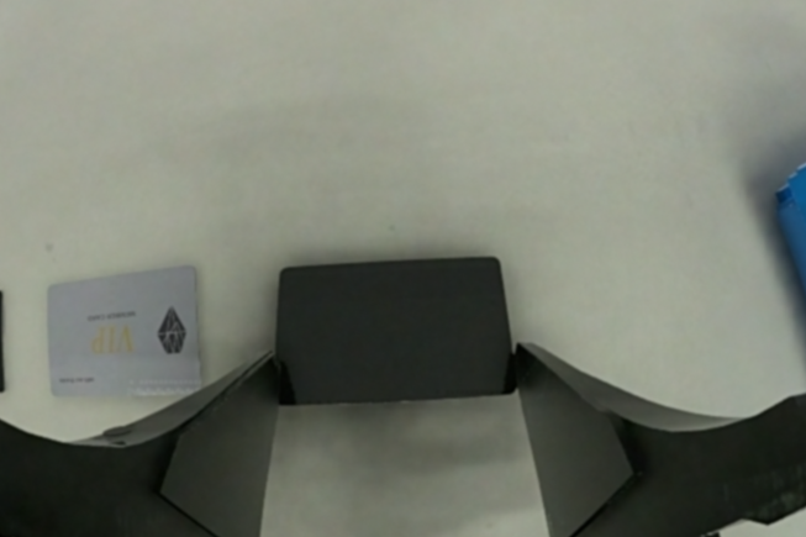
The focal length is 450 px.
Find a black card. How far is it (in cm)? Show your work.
Location: (398, 354)
Opposite edges: (275, 338), (509, 325)
Size in pixels = √((509 - 275)² + (338 - 325)²) = 234 px
Real size ≈ 8.6 cm
Depth = focal length · real size / size in pixels = 450 · 8.6 / 234 = 16.5 cm
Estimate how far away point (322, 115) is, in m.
0.18
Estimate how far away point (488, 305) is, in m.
0.16
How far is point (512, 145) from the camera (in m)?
0.19
